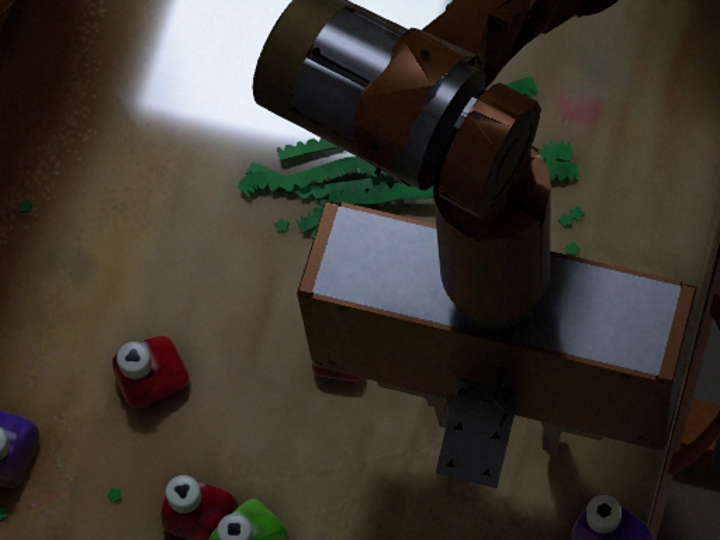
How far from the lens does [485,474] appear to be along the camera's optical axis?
1179 mm

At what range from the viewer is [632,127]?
1343 millimetres

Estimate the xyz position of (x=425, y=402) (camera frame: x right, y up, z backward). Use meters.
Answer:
(0.030, -0.061, -1.294)

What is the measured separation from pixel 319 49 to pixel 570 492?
345mm

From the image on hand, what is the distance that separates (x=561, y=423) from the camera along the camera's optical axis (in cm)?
118.6

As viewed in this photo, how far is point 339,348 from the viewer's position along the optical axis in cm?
117.6

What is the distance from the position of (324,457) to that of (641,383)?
21.8 cm

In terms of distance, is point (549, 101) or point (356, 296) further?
point (549, 101)

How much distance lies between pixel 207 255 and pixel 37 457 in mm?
126

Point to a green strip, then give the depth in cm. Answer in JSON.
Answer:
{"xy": [566, 155], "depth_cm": 133.6}

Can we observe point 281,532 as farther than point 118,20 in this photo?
No

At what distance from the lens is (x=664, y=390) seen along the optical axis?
1115 millimetres

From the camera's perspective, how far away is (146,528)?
127.8cm

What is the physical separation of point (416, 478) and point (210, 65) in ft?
0.779

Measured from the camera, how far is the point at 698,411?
2.062 meters

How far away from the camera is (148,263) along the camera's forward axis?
1.330 metres

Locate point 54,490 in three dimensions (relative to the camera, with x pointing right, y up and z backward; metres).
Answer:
(-0.141, -0.101, -1.288)

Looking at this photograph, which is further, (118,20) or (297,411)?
(118,20)

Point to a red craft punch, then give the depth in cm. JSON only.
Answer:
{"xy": [151, 362], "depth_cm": 128.2}
